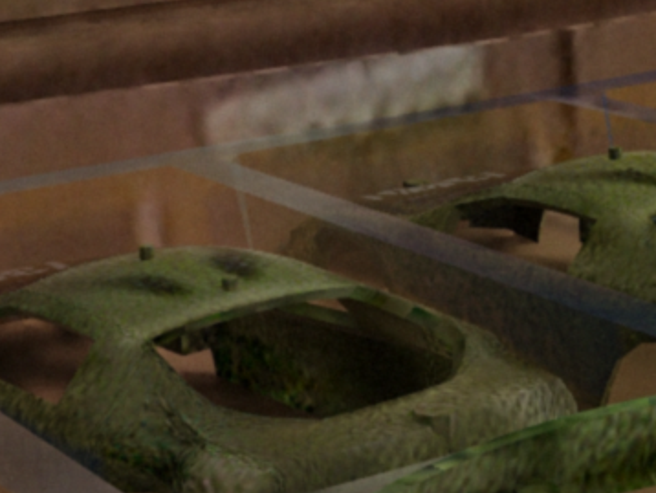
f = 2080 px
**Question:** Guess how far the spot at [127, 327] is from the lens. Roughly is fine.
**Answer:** About 0.25 m.

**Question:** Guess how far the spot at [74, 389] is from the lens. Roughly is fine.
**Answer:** About 0.25 m.

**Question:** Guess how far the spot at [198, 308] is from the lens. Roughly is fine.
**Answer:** About 0.25 m.

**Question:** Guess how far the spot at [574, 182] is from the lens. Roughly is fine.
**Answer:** About 0.31 m.

